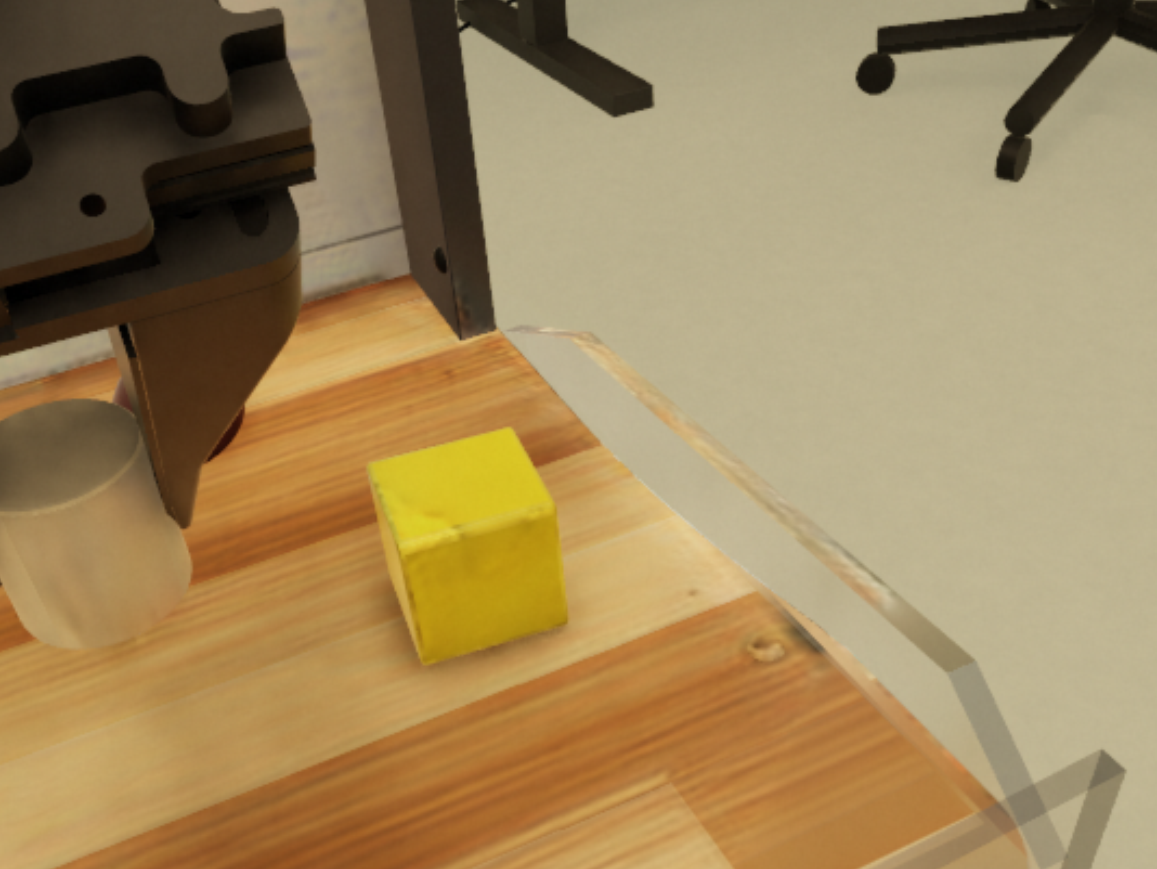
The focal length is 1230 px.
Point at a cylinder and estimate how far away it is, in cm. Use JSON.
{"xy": [29, 486], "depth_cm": 18.3}
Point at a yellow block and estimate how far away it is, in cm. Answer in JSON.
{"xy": [488, 560], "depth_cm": 21.9}
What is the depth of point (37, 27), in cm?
11.7
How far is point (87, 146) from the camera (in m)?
0.12
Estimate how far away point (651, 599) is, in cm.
23.9
